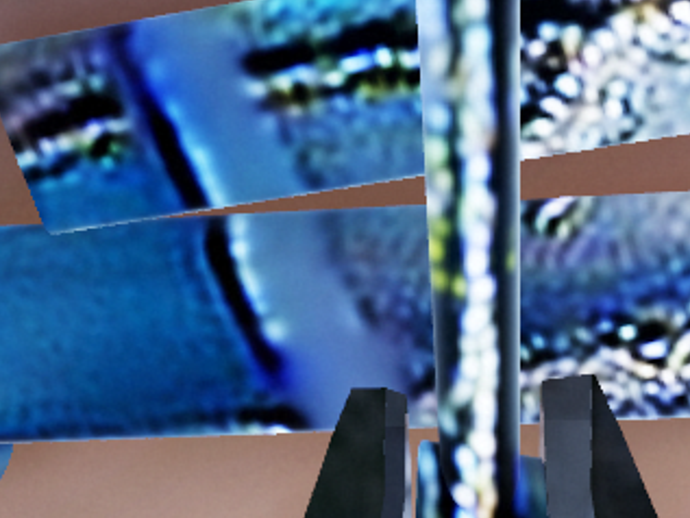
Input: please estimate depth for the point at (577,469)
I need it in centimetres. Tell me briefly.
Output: Looking through the camera, the point at (577,469) is about 13.2cm away.
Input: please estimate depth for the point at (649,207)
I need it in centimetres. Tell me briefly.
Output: Looking through the camera, the point at (649,207) is about 15.1cm away.
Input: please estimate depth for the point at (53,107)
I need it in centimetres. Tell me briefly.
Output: Looking through the camera, the point at (53,107) is about 15.1cm away.
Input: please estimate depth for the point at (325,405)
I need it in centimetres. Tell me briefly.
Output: Looking through the camera, the point at (325,405) is about 16.2cm away.
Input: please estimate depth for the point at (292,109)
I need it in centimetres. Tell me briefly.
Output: Looking through the camera, the point at (292,109) is about 14.8cm away.
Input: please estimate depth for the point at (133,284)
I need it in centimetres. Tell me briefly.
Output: Looking through the camera, the point at (133,284) is about 15.7cm away.
